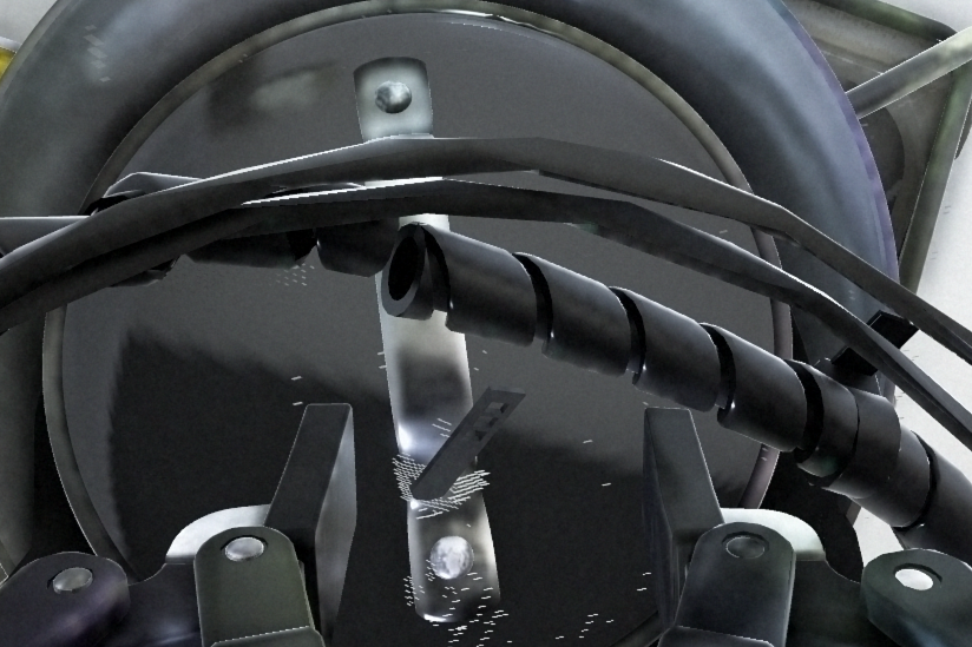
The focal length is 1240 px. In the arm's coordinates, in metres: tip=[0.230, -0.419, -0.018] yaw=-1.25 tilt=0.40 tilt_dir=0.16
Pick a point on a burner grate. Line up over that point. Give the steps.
Burner grate: at (900, 81)
Spot straight below the gripper: (484, 416)
Offset right in the image: about 0.110 m
Offset up in the image: about 0.081 m
Image right, in the arm's axes = (cos(yaw), sin(yaw)) = (cos(-1.25), sin(-1.25)) = (0.315, -0.949)
Image up, in the arm's axes = (-sin(yaw), cos(yaw)) = (0.949, 0.315)
Move = offset right * image right + offset up * image up = 0.110 * (0.315, -0.949) + 0.081 * (0.949, 0.315) = (0.112, -0.079) m
New position = tip + move = (0.230, -0.419) + (0.112, -0.079) = (0.342, -0.498) m
Distance to move = sqrt(0.112^2 + (-0.079)^2) = 0.137 m
Lined up already (within 0.02 m)? 0.137 >= 0.02, so no
